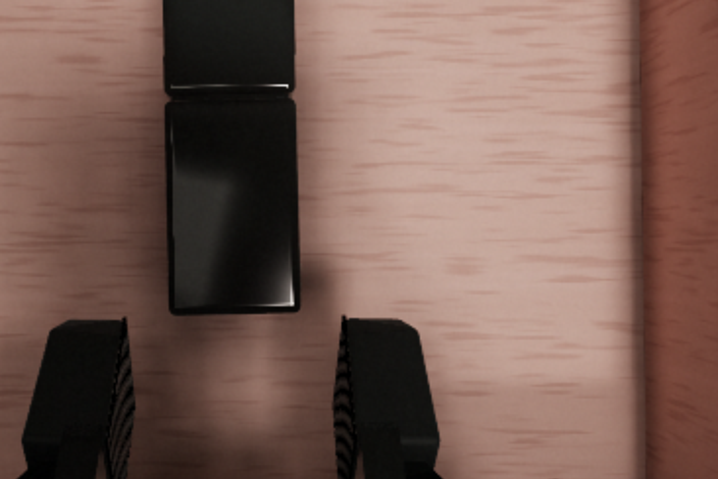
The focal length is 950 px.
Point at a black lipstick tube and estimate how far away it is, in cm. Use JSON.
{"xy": [205, 169], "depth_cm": 13.9}
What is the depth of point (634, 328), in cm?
15.9
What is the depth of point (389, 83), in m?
0.160
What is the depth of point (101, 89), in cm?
16.0
